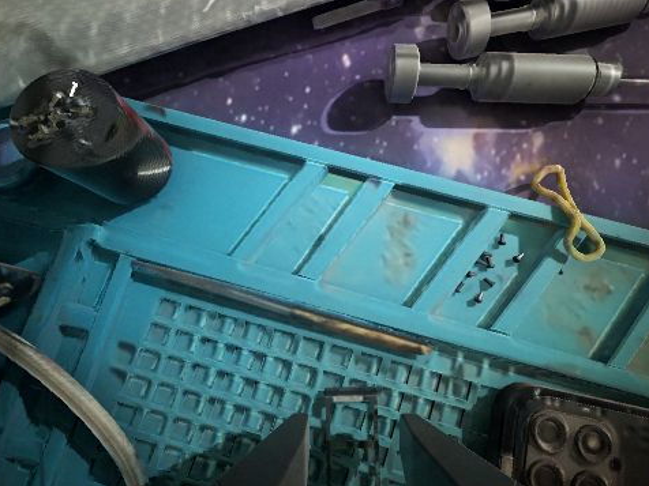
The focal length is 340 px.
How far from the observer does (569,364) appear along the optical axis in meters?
0.097

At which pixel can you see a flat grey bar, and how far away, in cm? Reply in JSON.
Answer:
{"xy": [329, 21], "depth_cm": 12.6}

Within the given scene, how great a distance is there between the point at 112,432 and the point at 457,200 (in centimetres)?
11.9

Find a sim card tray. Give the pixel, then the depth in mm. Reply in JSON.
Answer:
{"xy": [351, 394], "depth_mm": 99}

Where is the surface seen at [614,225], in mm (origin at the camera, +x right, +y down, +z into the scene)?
(90, -5, 104)

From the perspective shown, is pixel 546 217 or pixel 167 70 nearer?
pixel 546 217

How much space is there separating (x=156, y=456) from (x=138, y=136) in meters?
0.091

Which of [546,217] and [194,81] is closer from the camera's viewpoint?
[546,217]

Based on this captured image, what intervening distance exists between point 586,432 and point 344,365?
6.7 cm

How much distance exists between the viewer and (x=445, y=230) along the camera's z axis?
11.2 cm

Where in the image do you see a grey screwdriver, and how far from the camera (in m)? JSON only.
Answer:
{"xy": [566, 8], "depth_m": 0.112}

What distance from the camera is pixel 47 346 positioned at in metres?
0.104

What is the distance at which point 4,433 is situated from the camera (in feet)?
0.318

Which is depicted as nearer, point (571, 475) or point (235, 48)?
point (571, 475)

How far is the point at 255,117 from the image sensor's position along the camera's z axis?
0.124 m

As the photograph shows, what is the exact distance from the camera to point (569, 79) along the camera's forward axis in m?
0.108

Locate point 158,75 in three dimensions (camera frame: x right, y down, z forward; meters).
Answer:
(-0.060, -0.061, 0.128)

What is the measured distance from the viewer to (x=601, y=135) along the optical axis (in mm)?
119

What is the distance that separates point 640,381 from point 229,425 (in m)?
0.120

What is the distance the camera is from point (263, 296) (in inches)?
4.02

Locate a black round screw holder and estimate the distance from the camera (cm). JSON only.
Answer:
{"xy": [111, 144], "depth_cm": 8.8}
